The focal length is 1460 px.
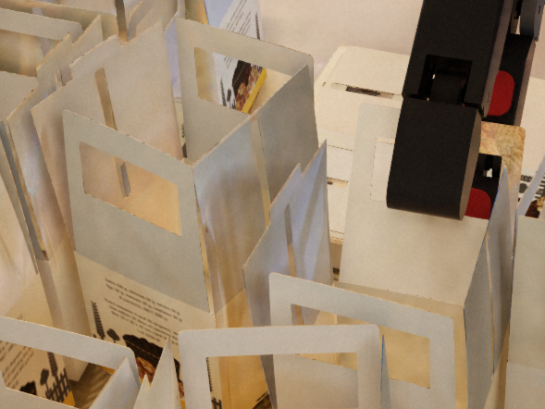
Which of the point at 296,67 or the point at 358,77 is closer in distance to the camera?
the point at 296,67

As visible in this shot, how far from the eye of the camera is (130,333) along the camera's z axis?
0.863m

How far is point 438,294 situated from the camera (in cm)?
79.7

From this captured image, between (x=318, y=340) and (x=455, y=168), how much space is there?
0.127 m

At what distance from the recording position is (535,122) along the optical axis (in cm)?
102.0

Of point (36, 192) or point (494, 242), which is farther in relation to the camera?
point (36, 192)

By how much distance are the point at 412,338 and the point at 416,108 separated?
0.156 meters

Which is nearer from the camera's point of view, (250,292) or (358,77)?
(250,292)

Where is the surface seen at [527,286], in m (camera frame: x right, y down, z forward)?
(0.126, 0.040, 0.717)

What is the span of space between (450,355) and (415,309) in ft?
0.096

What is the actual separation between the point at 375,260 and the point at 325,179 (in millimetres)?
67

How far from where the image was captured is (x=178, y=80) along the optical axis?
38.20 inches

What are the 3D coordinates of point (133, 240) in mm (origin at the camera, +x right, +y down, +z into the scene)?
(-76, 20, 800)

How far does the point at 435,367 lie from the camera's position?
67.2 centimetres

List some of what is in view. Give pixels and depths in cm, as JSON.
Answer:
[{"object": "white box", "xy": [368, 390], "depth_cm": 67.0}]

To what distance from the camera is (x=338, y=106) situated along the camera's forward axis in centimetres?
104.7

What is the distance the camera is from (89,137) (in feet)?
2.544

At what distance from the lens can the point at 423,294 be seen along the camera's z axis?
80.0cm
